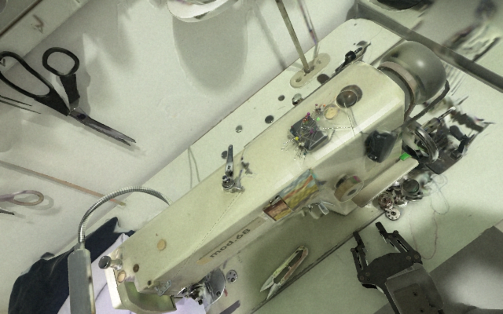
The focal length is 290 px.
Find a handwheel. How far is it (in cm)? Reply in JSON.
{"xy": [413, 51], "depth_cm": 36.0}
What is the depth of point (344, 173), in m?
0.389
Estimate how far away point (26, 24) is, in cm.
38.9
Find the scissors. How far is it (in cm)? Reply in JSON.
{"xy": [56, 101], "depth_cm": 47.1}
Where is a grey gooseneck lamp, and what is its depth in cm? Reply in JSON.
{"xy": [82, 282], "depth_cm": 31.9}
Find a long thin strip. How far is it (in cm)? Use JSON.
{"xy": [47, 177], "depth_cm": 55.7}
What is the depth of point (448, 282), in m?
0.820
